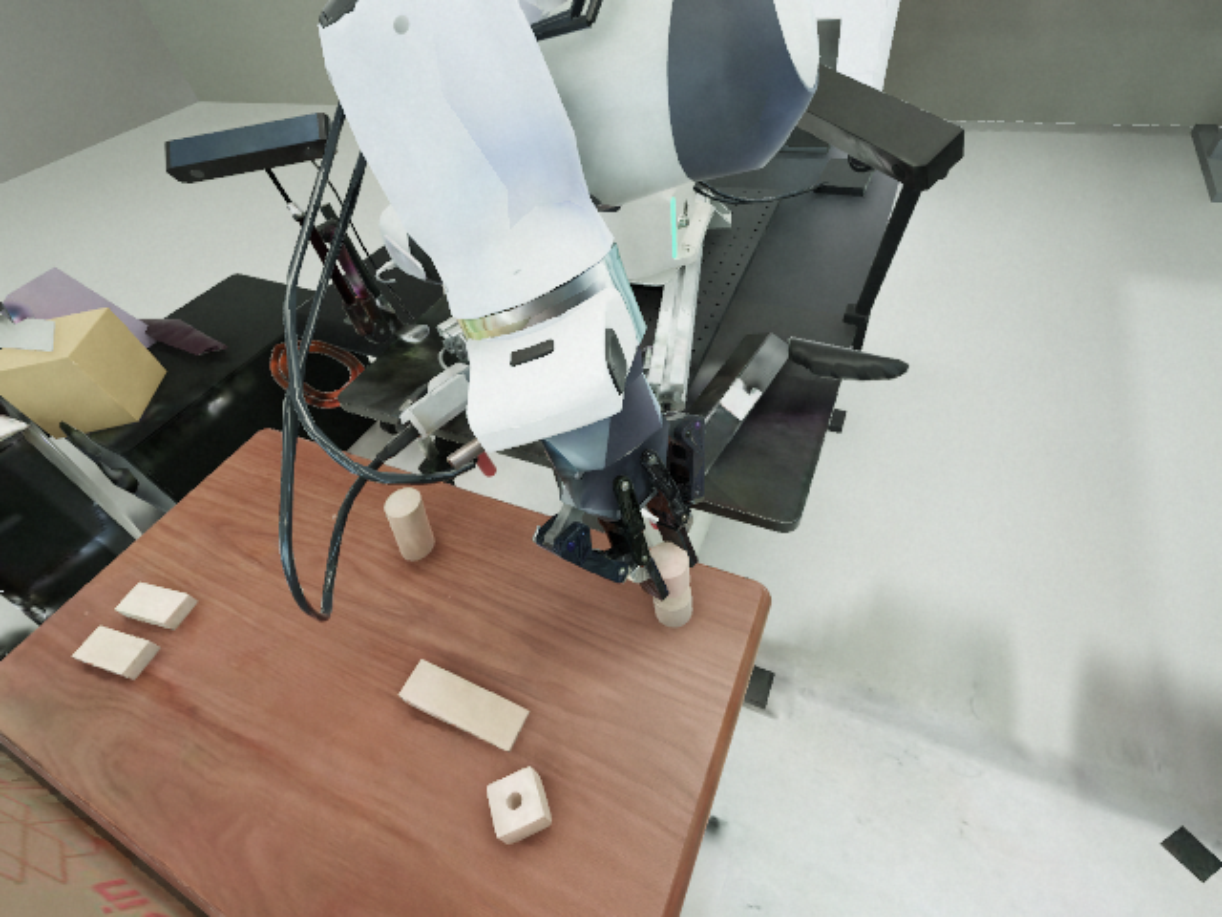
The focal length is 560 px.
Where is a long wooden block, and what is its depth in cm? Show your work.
Location: (442, 688)
Endpoints: (408, 678), (519, 731)
Size in the image = sqrt((519 - 408)^2 + (731 - 678)^2) = 123 px
True size: about 9.1 cm
Distance from the camera = focal length * true size / size in the image = 560 * 9.1 / 123 = 41.4 cm
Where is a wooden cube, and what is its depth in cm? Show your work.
Location: (505, 801)
Endpoints: (492, 814), (545, 796)
Size in the image = sqrt((545 - 492)^2 + (814 - 796)^2) = 56 px
True size: about 3.3 cm
Distance from the camera = focal length * true size / size in the image = 560 * 3.3 / 56 = 33.0 cm
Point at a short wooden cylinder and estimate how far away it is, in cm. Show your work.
Location: (678, 581)
Endpoints: (664, 542), (683, 592)
Size in the image = sqrt((683 - 664)^2 + (592 - 542)^2) = 53 px
True size: about 3.7 cm
Distance from the camera = focal length * true size / size in the image = 560 * 3.7 / 53 = 39.1 cm
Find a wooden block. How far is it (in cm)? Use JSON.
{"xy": [123, 661], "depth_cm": 46.0}
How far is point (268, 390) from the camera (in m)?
1.447
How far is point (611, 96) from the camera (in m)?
0.251
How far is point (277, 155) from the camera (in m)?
0.577
